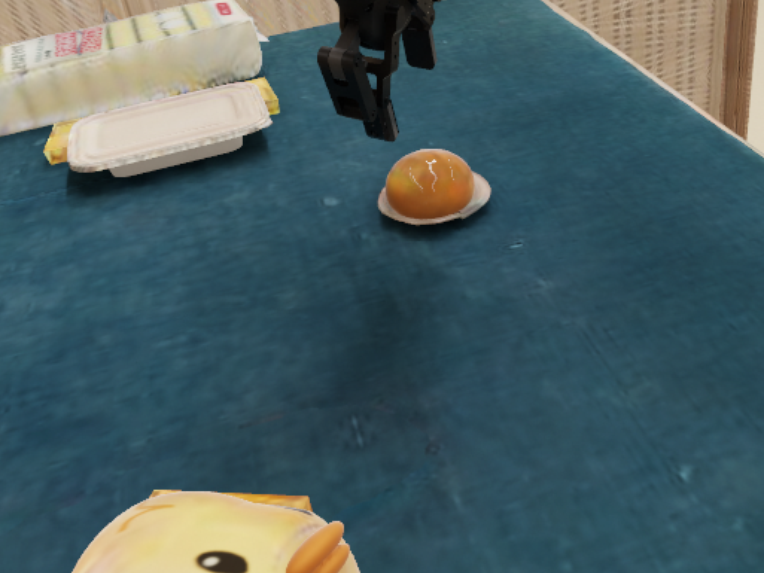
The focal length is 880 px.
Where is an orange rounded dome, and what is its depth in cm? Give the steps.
Position in the image: (432, 198)
Edge pixels: (386, 186), (489, 186)
Size in the image = 489 - 386 = 103 px
True size ≈ 8.5 cm
Depth = focal length * true size / size in the image = 880 * 8.5 / 103 = 72.6 cm
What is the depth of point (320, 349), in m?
0.576
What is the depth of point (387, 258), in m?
0.658
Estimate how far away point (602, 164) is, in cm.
73.9
